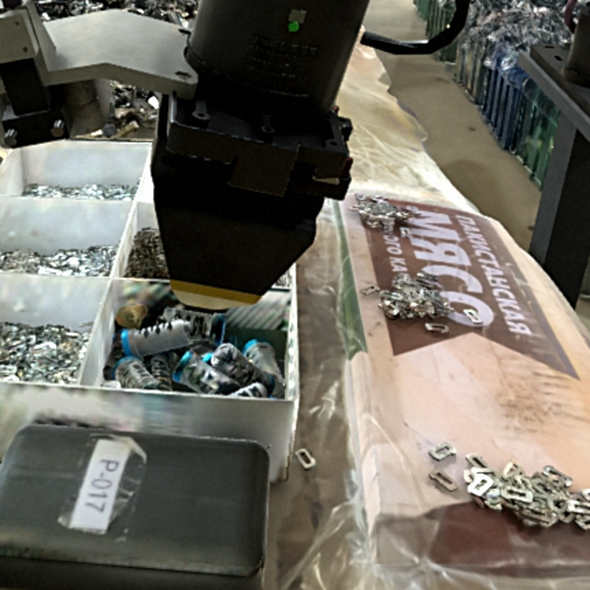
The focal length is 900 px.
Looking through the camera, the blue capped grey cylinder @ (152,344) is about forty-one centimetres away.
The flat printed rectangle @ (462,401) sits forty-three centimetres from the camera.
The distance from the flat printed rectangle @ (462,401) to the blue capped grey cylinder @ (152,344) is fourteen centimetres.
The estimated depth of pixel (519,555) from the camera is thirty-six centimetres.
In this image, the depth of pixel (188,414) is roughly thirty-six centimetres.
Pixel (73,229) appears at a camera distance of fifty-one centimetres.
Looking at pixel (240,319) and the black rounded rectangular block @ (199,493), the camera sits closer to the black rounded rectangular block @ (199,493).
